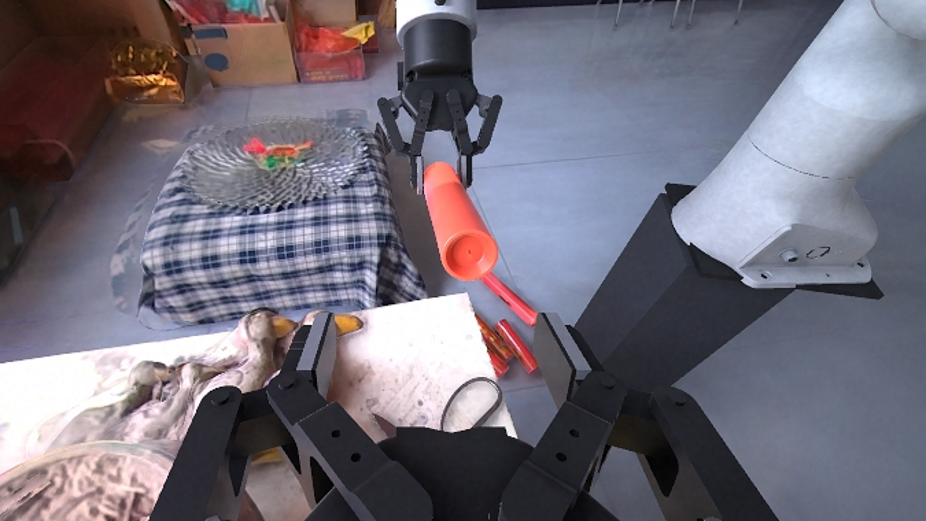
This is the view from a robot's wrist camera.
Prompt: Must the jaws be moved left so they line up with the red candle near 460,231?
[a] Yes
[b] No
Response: b

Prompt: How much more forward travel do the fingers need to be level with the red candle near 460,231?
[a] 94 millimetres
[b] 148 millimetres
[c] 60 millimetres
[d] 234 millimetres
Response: a

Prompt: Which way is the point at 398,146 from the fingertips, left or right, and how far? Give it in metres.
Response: left: 0.020 metres

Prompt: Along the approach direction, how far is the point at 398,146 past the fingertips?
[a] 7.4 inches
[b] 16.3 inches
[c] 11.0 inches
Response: c

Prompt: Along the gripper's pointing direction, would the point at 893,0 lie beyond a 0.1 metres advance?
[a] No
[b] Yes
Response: b

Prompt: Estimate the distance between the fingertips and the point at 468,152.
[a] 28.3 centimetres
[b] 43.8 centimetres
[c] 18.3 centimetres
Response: a

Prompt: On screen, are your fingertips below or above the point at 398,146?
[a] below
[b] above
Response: a

